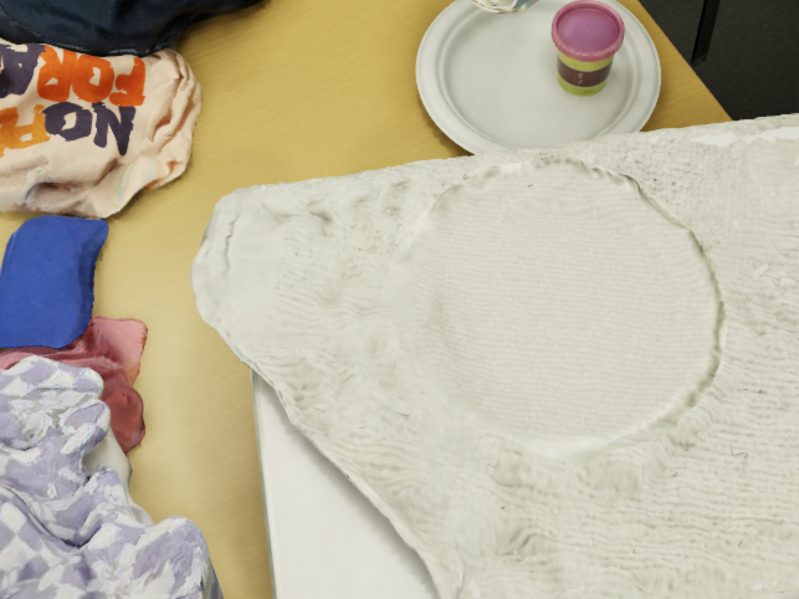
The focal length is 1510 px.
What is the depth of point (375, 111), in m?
1.073
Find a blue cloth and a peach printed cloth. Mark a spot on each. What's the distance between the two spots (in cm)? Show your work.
Blue cloth: pixel (41, 261), depth: about 97.5 cm
Peach printed cloth: pixel (124, 132), depth: about 102.9 cm
Difference in the image plane: about 9.5 cm
Depth difference = 102.9 - 97.5 = 5.4 cm
Total distance = sqrt(difference in the image plane^2 + depth difference^2) = sqrt(9.5^2 + 5.4^2) = 10.9 cm
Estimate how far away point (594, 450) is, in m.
0.752
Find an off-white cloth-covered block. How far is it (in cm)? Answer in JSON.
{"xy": [544, 305], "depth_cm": 80.7}
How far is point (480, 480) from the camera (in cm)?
73.6
